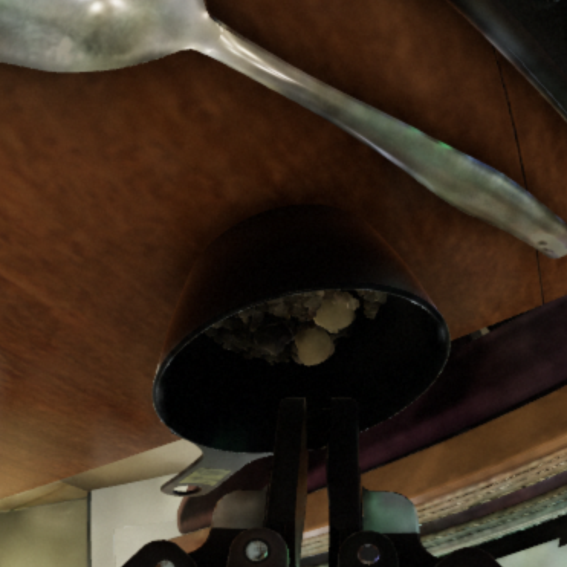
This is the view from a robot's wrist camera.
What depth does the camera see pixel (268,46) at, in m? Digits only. 0.095
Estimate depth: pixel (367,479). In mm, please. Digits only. 301
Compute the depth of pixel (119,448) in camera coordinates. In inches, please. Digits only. 9.7
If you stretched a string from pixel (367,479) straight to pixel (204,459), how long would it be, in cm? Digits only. 17.6
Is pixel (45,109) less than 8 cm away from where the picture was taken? No
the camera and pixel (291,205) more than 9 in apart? No
